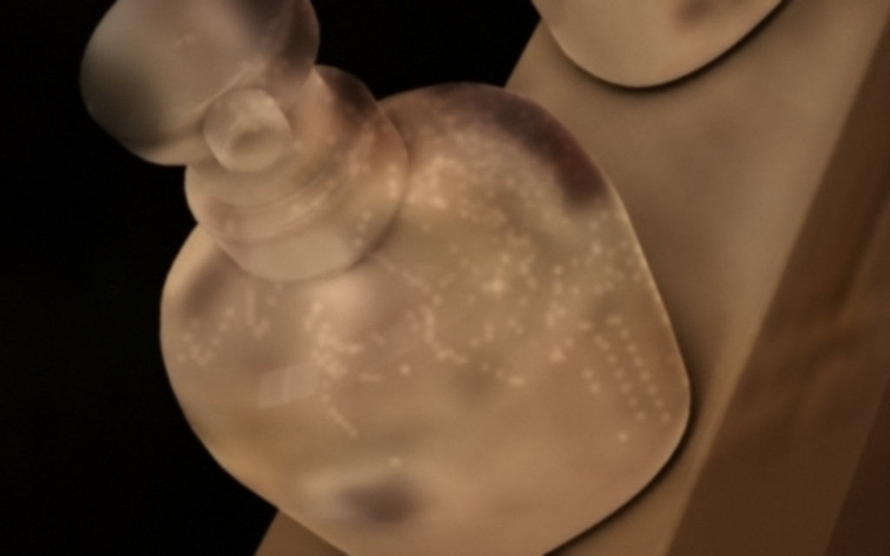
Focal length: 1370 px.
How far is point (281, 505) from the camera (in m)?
0.253
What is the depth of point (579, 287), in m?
0.232
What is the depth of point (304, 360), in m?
0.224
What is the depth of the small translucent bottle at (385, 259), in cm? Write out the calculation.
Actual span ≈ 8.4 cm
Edge pixels: (160, 329), (615, 189)
Span in the image = √((615 - 160)² + (329 - 189)²) = 476 px
Depth = focal length · actual span / span in the image = 1370 · 8.4 / 476 = 24.2 cm
